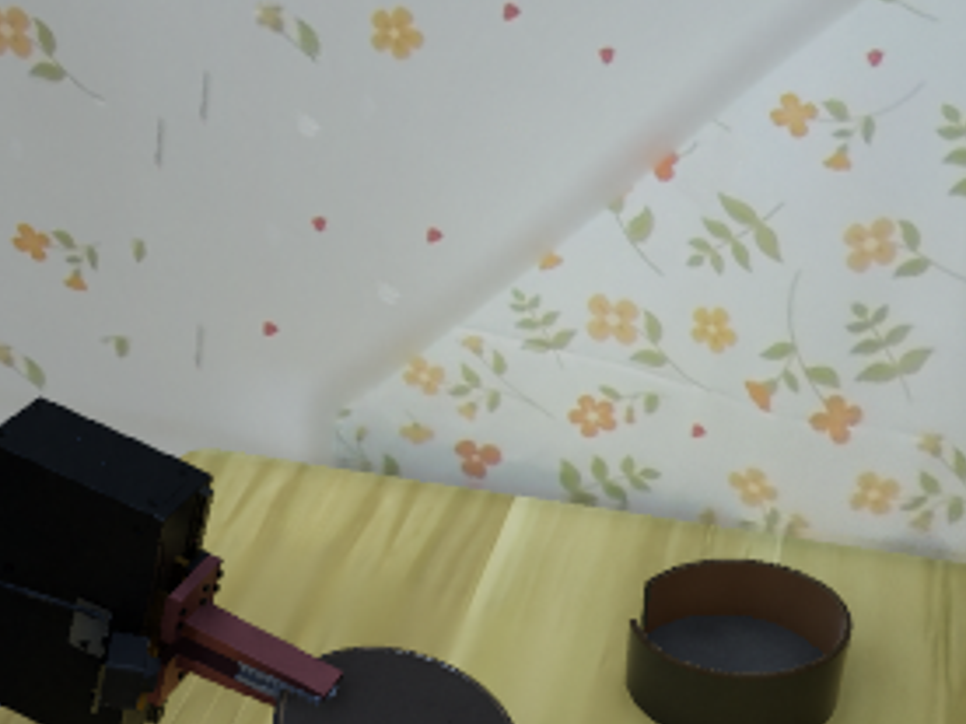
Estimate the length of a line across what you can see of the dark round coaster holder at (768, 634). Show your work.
True size: about 11.6 cm
Edge pixels: (627, 654), (846, 654)
Size in the image = 846 - 627 = 219 px
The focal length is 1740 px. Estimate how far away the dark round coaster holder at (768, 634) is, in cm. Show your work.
Depth = focal length * true size / size in the image = 1740 * 11.6 / 219 = 92.2 cm
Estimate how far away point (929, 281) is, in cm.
101.2
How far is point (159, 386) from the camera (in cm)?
115.1
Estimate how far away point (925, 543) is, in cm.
108.3
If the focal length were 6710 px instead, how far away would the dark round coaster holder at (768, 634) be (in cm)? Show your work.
Depth = focal length * true size / size in the image = 6710 * 11.6 / 219 = 355.4 cm
